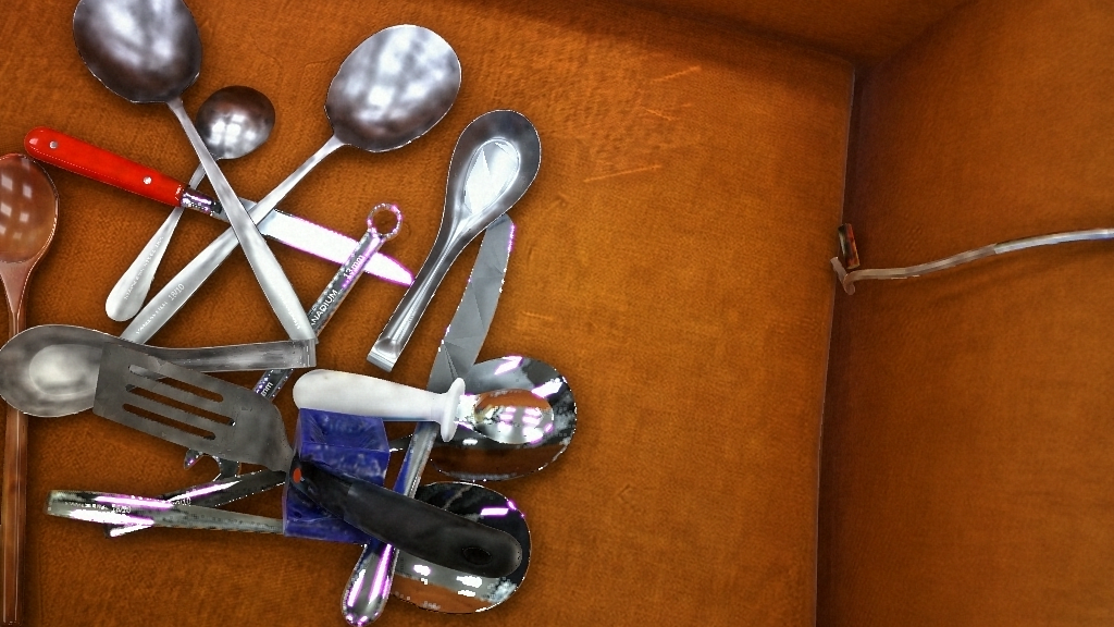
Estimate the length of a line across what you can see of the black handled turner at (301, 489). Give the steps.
Actual size ≈ 6.1 cm
Opposite edges: (288, 536), (324, 410)
Size in the image = √((324 - 288)² + (536 - 410)²) = 131 px
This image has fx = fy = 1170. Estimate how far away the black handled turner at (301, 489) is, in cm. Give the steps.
Depth = focal length · actual size / size in the image = 1170 · 6.1 / 131 = 54.5 cm
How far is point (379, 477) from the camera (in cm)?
53.1
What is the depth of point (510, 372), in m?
0.593
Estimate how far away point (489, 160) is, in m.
0.624
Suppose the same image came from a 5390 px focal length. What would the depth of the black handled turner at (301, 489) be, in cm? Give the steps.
Depth = focal length · actual size / size in the image = 5390 · 6.1 / 131 = 251.0 cm
